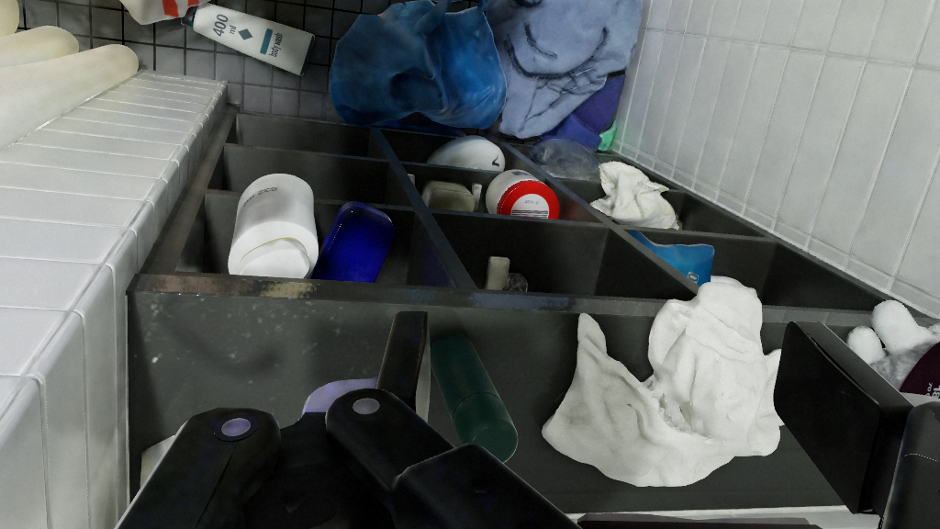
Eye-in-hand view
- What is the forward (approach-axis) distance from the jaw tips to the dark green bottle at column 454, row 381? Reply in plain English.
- About 311 mm, forward only.
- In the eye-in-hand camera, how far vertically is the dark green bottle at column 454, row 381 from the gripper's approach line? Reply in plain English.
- Target offset 189 mm down.
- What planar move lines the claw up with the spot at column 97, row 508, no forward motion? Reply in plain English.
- Just 275 mm left and 242 mm down.
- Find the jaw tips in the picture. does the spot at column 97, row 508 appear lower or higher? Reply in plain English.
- The spot at column 97, row 508 is lower in the picture.
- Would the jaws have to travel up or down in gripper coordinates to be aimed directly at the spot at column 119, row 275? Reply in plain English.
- It's down in the gripper's frame.
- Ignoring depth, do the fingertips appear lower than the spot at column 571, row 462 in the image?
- No.
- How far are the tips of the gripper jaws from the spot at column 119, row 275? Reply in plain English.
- That's about 425 mm.
